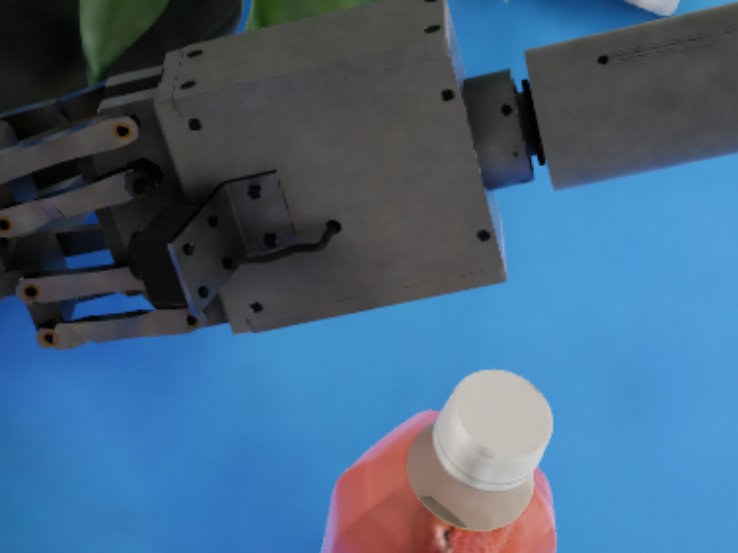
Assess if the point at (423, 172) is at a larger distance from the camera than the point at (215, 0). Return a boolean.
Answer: False
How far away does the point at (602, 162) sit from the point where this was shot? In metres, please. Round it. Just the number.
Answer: 0.57
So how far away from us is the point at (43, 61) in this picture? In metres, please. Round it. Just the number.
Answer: 0.74
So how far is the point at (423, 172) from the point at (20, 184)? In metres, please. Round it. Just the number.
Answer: 0.13
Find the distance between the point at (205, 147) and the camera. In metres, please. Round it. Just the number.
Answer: 0.57
